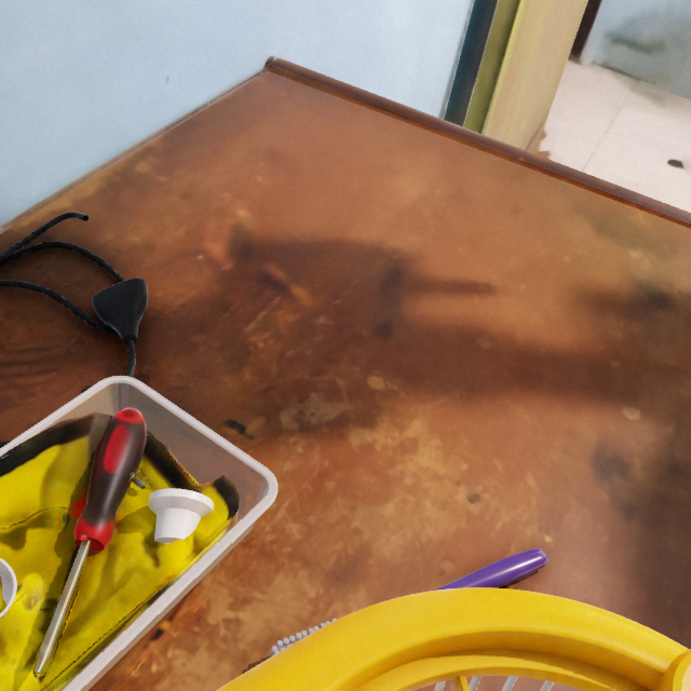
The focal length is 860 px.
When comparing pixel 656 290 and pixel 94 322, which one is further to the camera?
pixel 656 290

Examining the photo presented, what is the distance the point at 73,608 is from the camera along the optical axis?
1.240 ft

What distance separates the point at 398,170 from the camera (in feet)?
2.41

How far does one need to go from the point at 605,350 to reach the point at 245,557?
0.993ft

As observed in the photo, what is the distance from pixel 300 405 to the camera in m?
0.52

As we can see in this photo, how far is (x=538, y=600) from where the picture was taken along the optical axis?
0.30 m

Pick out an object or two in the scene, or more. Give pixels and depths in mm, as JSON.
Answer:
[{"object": "white plastic cap", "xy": [177, 515], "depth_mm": 401}, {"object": "translucent plastic tray", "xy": [202, 455], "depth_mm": 447}, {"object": "purple toothbrush", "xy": [509, 573], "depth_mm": 438}, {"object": "black power cord", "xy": [109, 307], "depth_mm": 525}]

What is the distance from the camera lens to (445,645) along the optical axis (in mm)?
287

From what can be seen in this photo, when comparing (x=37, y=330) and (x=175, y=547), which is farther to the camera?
(x=37, y=330)

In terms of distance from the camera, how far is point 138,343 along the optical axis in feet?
1.74

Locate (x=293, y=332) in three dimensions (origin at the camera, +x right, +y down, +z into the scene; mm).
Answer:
(-34, -9, 562)

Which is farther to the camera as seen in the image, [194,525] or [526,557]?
[526,557]

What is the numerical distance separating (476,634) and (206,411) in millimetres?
253

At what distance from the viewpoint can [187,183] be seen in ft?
2.19

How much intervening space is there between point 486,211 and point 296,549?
0.37 m

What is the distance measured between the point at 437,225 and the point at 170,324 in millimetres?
242

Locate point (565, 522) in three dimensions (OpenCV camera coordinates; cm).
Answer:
(12.3, 9.9, 48.2)

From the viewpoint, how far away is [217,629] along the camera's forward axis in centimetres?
40.2
